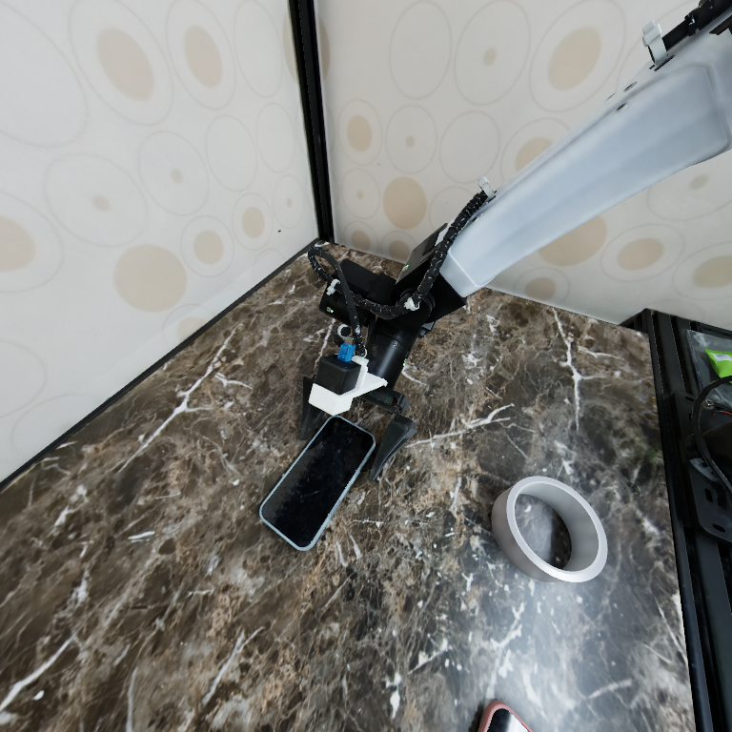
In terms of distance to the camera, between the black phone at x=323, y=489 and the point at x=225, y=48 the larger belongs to the point at x=225, y=48.
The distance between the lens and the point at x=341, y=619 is 10.4 inches.
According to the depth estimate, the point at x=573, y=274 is 22.0 inches from the camera.
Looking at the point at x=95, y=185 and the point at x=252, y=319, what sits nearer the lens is the point at x=95, y=185.
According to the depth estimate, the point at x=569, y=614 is 10.5 inches from the camera.
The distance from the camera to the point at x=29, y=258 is 12.6 inches.
